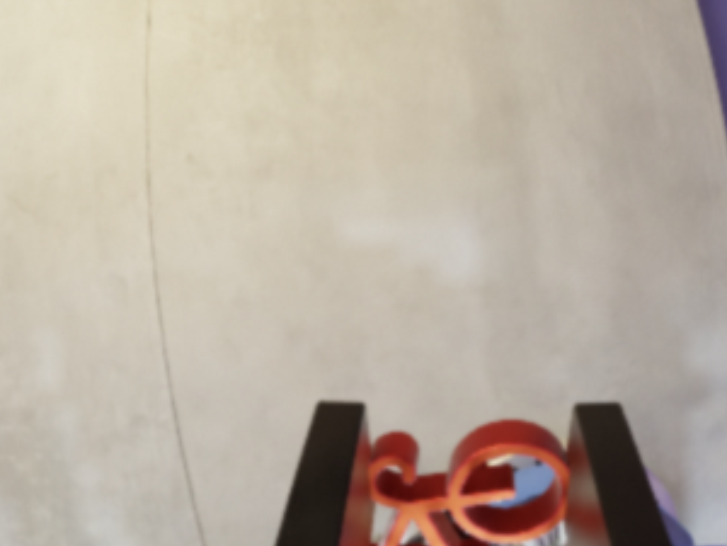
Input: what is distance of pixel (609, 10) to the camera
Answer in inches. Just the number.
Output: 7.5
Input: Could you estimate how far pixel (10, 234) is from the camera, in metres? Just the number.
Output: 0.210
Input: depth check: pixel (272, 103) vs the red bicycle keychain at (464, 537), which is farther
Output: pixel (272, 103)
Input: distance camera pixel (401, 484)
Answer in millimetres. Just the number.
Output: 87
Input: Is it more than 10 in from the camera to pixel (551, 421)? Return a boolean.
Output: False
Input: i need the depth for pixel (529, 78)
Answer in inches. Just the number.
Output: 7.6
